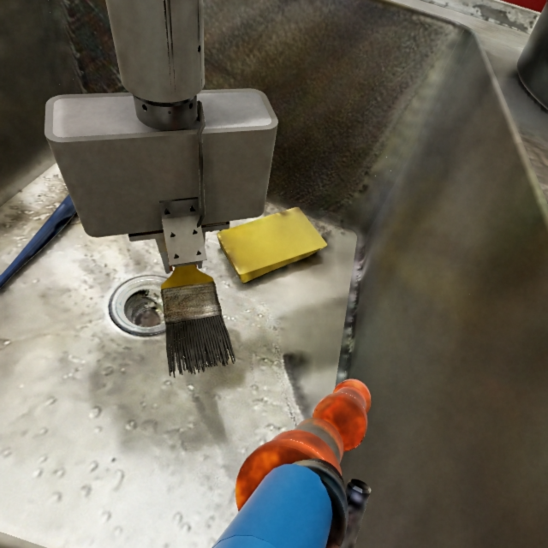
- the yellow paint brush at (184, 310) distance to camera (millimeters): 313
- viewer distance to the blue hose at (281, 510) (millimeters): 71
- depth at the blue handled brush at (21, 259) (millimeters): 434
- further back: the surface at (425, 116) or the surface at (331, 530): surface at (425, 116)
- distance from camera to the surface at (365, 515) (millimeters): 263
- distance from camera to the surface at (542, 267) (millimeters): 168
